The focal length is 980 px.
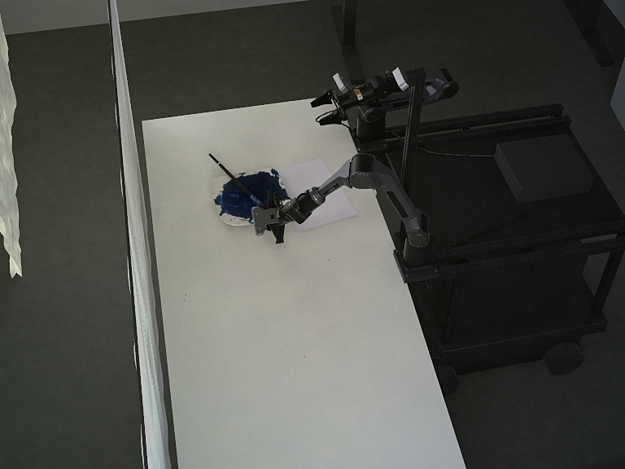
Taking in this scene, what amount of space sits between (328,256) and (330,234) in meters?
0.095

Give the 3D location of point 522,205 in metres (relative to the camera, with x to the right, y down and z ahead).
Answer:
(0.704, -0.097, 3.293)

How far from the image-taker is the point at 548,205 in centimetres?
329.6

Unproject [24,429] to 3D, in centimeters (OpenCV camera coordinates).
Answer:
(-102.8, 69.4, 349.2)

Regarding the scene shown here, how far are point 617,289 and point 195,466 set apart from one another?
2.150 meters

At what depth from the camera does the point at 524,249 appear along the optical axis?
316.4cm

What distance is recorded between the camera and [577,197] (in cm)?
332.6

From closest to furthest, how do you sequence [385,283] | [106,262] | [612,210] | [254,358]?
[254,358] < [385,283] < [612,210] < [106,262]

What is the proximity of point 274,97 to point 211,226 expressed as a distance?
5.810 feet

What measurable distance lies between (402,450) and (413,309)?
0.489 m

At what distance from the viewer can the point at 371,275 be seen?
3035 mm

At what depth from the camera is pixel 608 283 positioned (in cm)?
344.7

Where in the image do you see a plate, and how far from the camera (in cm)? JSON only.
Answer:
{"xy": [232, 206], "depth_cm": 321.2}

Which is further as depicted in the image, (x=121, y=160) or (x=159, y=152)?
(x=159, y=152)

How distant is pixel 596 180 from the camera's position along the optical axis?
339.5 centimetres

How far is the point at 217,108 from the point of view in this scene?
4.735 meters

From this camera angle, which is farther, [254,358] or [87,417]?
[87,417]

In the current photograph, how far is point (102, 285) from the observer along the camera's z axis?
3958mm
